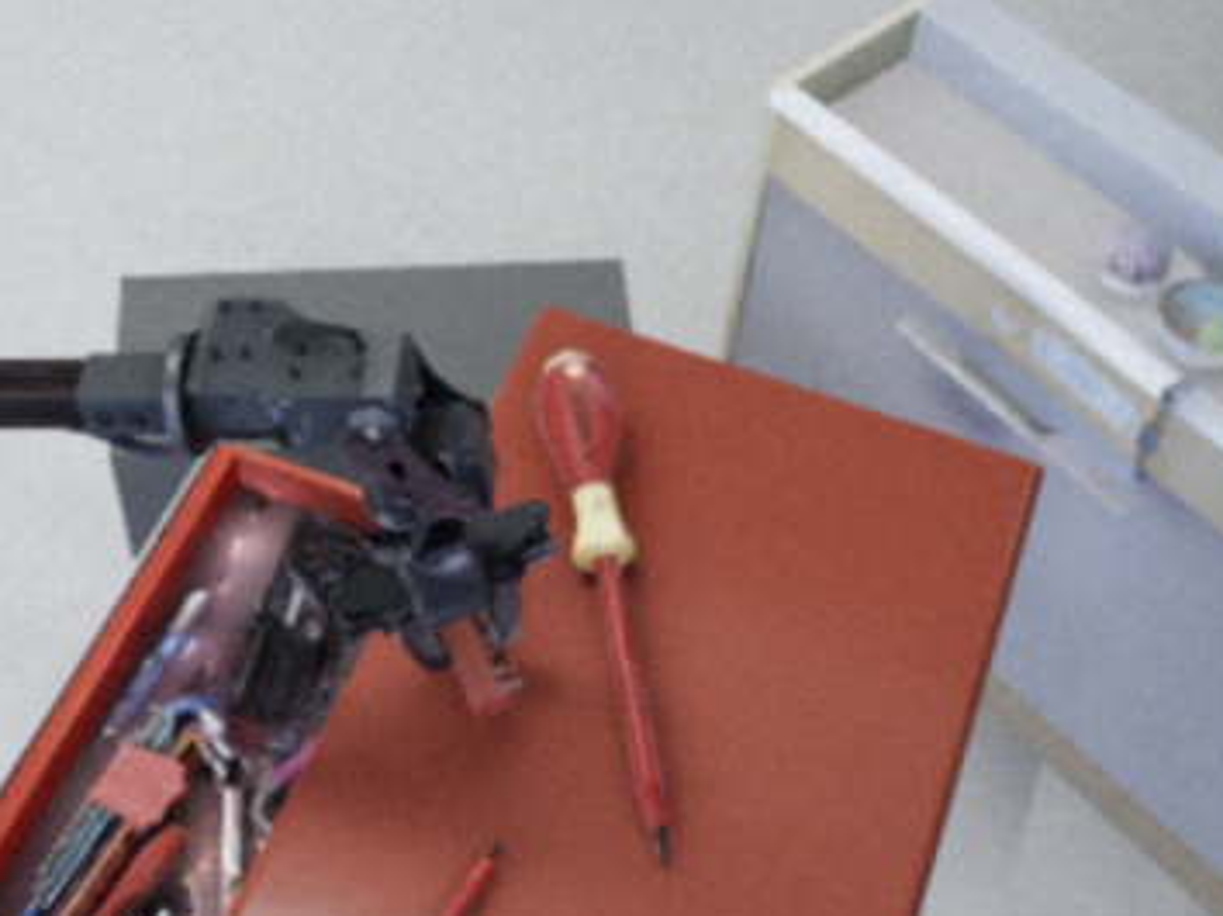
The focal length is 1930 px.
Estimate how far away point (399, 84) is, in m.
2.592
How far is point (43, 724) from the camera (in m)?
1.054
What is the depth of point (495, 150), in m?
2.510
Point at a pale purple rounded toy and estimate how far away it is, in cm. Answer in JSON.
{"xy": [1138, 271], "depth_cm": 163.4}
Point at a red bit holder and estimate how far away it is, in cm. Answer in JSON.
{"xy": [464, 665], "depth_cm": 84.0}
